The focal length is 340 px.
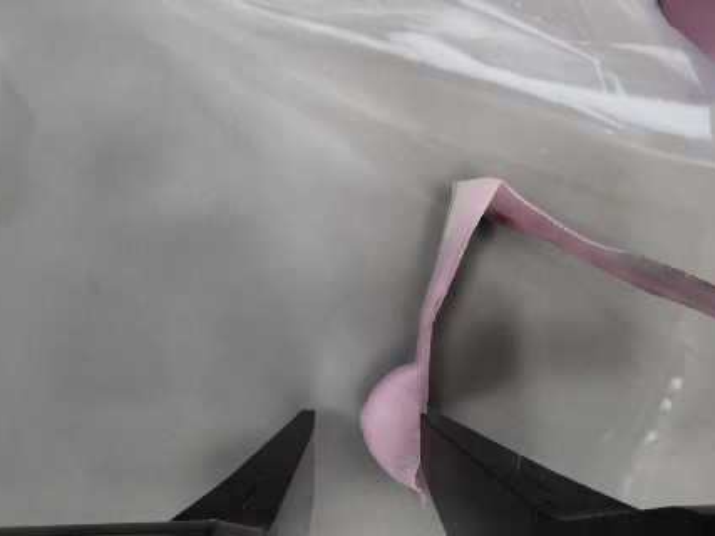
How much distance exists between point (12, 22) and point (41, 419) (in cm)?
13.6

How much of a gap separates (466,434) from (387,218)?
2.62 inches

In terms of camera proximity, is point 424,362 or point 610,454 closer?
point 424,362

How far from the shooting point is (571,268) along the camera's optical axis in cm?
12.1

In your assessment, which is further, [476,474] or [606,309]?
[606,309]

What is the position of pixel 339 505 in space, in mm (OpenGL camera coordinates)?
(-6, -74, -105)

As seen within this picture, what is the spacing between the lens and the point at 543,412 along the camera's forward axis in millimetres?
117

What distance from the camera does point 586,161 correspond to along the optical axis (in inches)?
4.96

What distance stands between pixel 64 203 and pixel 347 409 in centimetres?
11.5

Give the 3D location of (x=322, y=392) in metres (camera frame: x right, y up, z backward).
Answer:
(-0.012, -0.040, -0.107)

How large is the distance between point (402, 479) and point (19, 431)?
0.384 feet

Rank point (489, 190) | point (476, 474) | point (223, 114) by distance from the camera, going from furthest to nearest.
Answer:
point (223, 114) → point (489, 190) → point (476, 474)

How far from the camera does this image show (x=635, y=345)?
4.81 inches

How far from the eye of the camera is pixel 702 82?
134 millimetres

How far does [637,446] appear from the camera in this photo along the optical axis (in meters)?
0.120

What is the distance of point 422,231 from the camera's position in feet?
0.380

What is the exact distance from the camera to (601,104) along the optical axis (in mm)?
128
